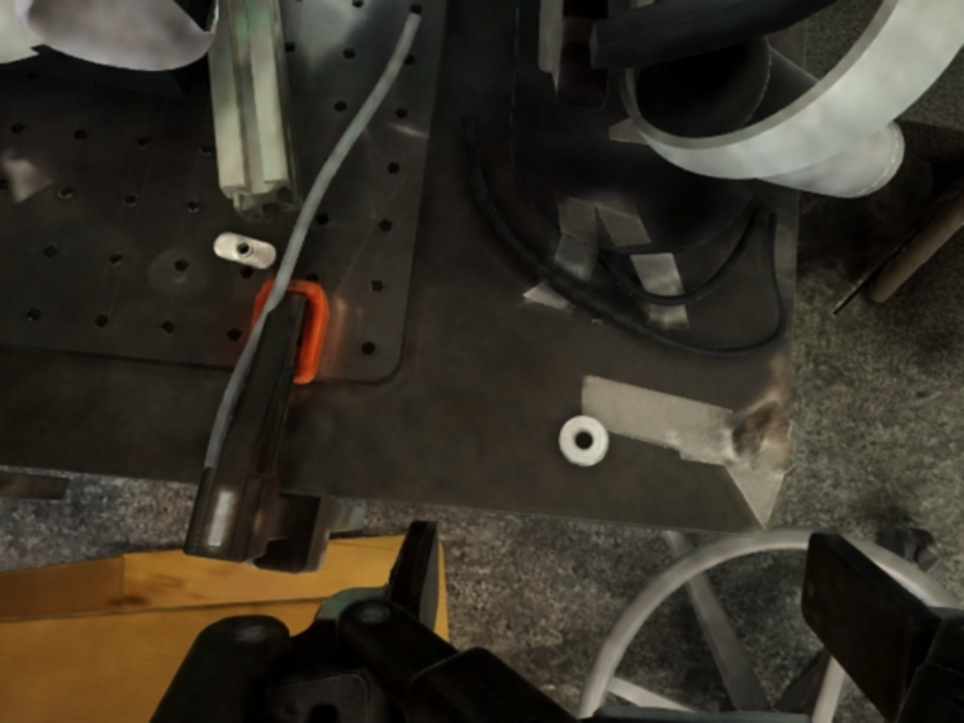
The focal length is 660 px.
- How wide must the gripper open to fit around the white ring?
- 19 millimeters.
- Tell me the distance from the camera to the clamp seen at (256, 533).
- 212 millimeters.
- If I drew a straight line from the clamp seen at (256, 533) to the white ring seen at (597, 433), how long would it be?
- 129 millimeters.
